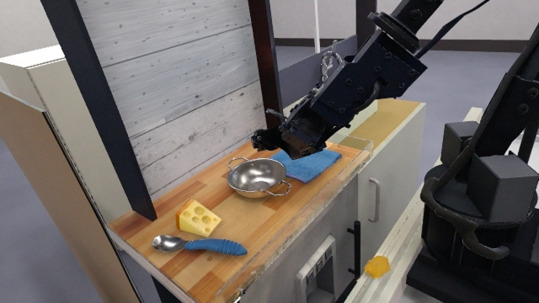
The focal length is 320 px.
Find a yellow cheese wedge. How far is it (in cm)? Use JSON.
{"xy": [195, 221], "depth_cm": 44.7}
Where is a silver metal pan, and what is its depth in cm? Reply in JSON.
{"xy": [269, 171], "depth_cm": 54.5}
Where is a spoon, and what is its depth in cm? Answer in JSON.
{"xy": [178, 242], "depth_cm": 43.5}
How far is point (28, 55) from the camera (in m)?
1.008
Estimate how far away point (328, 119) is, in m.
0.279
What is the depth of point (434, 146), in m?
1.503
